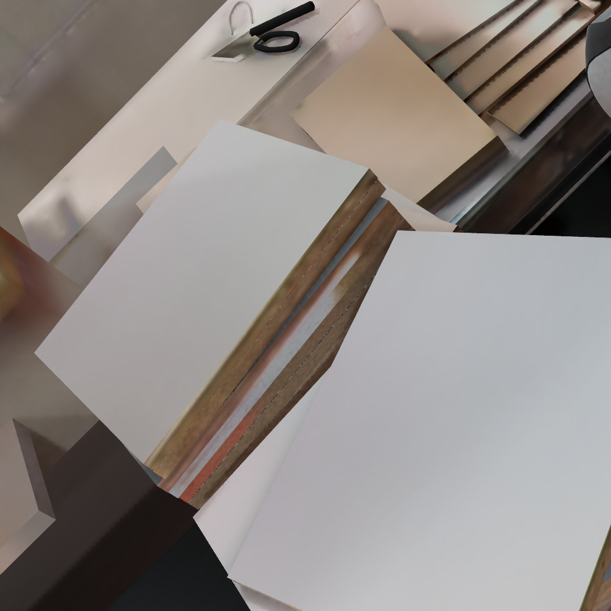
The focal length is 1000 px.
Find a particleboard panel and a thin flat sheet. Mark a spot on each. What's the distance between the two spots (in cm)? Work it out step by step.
Particleboard panel: at (376, 244), depth ~ 76.9 cm
Thin flat sheet: at (484, 73), depth ~ 106.7 cm
Difference across the image ~ 24.4 cm
Depth difference = 106.7 - 76.9 = 29.8 cm
Straight-line distance = sqrt(difference across the image**2 + depth difference**2) = sqrt(24.4**2 + 29.8**2) = 38.5 cm
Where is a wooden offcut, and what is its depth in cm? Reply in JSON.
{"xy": [376, 127], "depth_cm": 111.2}
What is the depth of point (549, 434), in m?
0.562
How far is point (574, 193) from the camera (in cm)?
106.7
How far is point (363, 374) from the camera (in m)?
0.678
